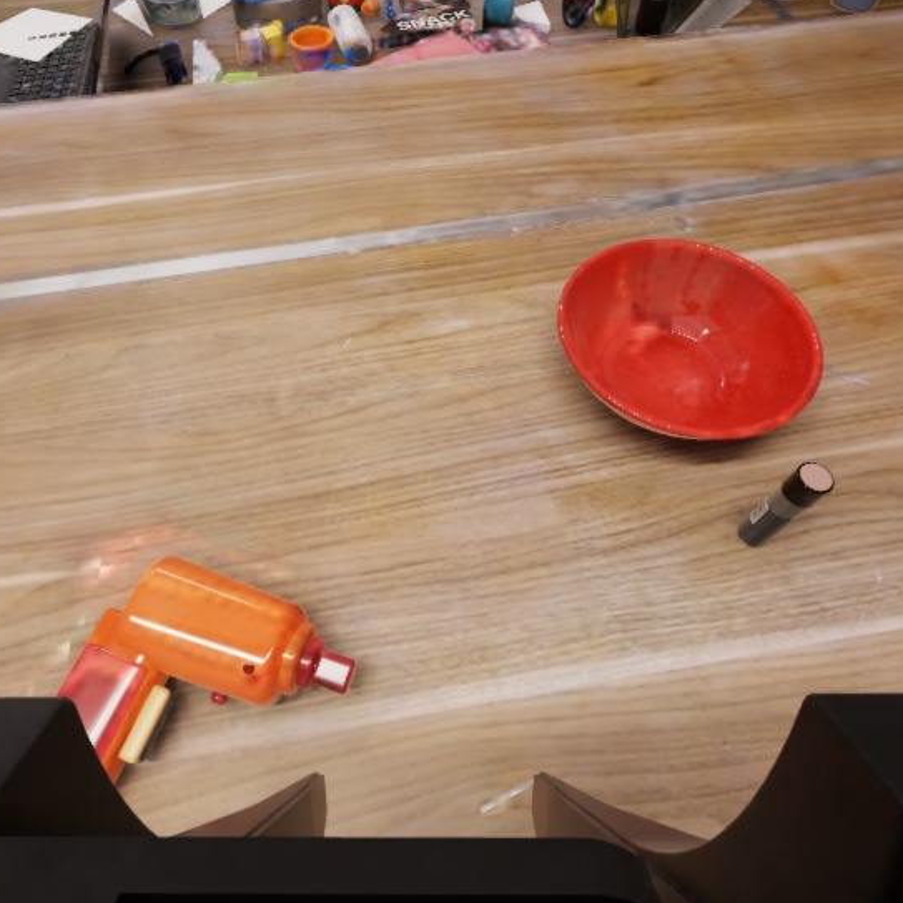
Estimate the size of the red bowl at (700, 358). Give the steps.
Real size: about 16.1 cm
Edge pixels: (560, 339), (819, 339)
Size in the image = 819 - 560 = 259 px
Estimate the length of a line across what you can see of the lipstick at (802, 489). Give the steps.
Real size: about 2.4 cm
Edge pixels: (790, 502), (825, 467)
Size in the image = sqrt((825 - 790)^2 + (502 - 467)^2) = 49 px
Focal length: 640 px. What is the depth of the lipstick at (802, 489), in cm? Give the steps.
Distance from the camera = focal length * real size / size in the image = 640 * 2.4 / 49 = 31.3 cm
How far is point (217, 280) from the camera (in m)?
0.514
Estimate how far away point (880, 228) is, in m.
0.533
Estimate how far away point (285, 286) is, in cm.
50.9
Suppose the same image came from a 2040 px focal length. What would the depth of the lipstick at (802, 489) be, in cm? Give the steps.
Distance from the camera = focal length * real size / size in the image = 2040 * 2.4 / 49 = 99.9 cm
